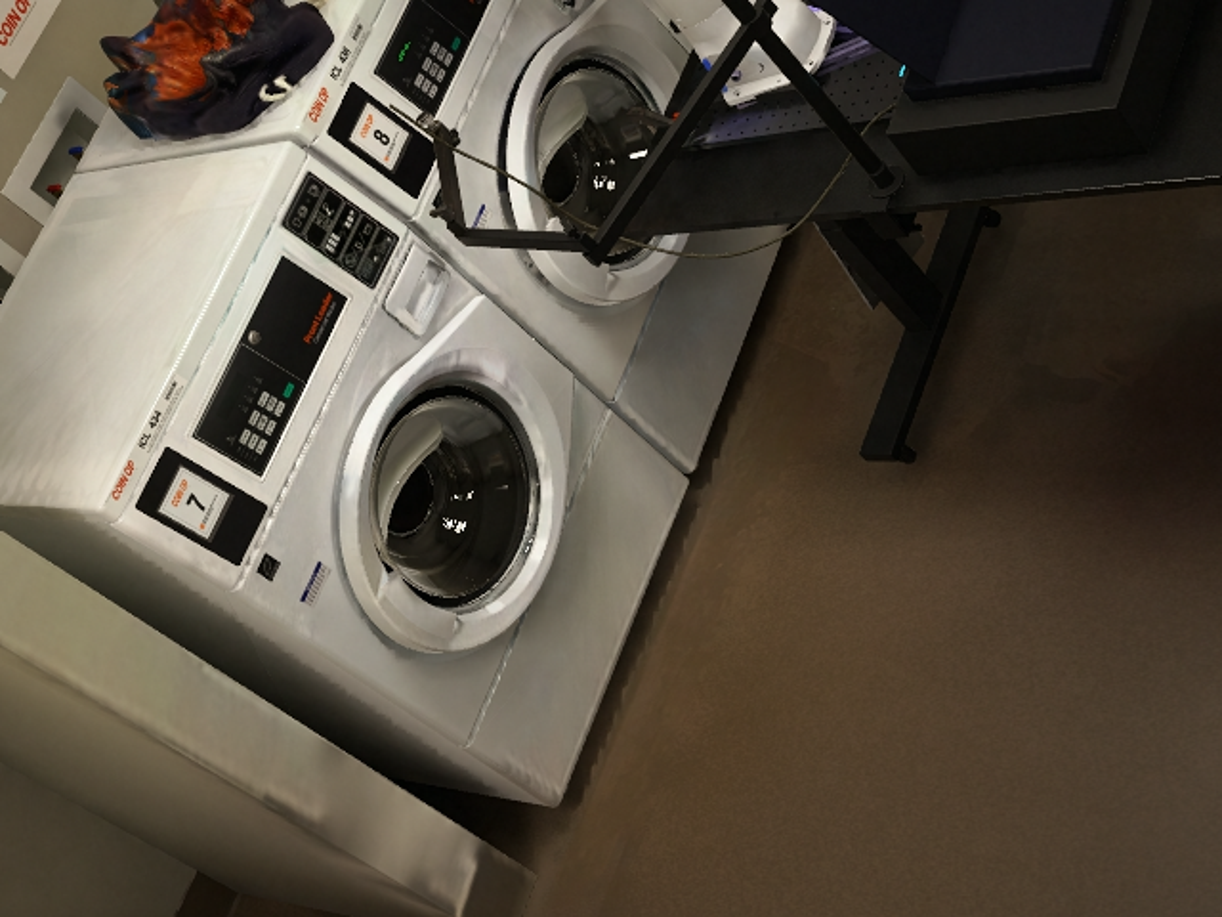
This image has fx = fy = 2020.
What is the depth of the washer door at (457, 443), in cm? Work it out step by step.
True size ≈ 58.5 cm
Edges: (442, 653), (468, 304)
Size in pixels = √((468 - 442)² + (653 - 304)²) = 350 px
Depth = focal length × true size / size in pixels = 2020 × 58.5 / 350 = 337.6 cm
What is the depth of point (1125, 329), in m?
3.495
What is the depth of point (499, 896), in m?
3.572
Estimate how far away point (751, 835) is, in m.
3.401
